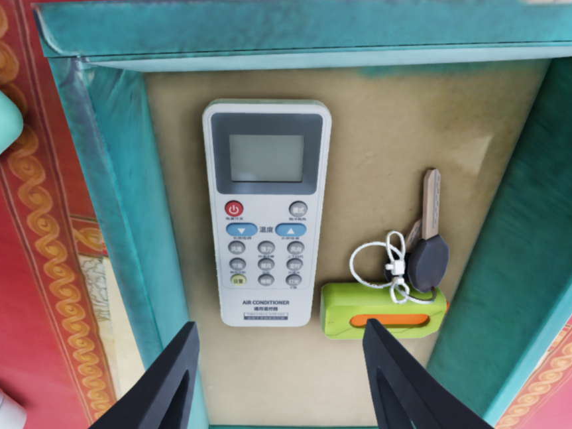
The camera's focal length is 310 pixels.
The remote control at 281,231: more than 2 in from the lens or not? Yes
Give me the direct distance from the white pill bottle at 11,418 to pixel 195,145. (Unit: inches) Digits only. 10.6
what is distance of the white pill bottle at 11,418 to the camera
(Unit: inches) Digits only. 9.2
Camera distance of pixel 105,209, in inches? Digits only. 4.0
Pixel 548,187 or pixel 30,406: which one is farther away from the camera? pixel 30,406
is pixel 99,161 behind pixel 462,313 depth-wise No
